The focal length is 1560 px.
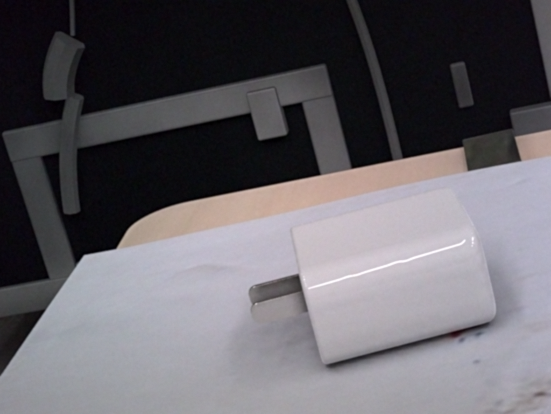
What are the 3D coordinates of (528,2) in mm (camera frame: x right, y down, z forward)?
(295, -238, 1819)

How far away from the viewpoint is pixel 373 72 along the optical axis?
186.0cm

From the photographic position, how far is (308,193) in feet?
2.035

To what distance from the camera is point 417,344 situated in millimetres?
420

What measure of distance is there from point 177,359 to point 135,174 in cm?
152.6

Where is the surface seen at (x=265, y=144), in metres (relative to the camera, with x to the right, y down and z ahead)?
(-0.013, -0.077, 1.929)

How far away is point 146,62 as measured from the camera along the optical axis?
1913mm

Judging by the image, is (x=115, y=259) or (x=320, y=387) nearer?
(x=320, y=387)

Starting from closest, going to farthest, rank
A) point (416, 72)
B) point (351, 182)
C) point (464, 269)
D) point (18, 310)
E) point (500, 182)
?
point (464, 269) → point (500, 182) → point (351, 182) → point (416, 72) → point (18, 310)

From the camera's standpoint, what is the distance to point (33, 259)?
2.032 meters

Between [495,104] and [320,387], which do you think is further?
[495,104]

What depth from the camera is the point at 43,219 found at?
2003 millimetres

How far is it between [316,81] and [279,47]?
0.060 m

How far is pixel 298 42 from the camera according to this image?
1876mm

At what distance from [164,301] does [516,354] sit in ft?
0.461

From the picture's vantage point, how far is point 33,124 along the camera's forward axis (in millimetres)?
1964

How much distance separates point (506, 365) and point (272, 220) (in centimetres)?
16.9
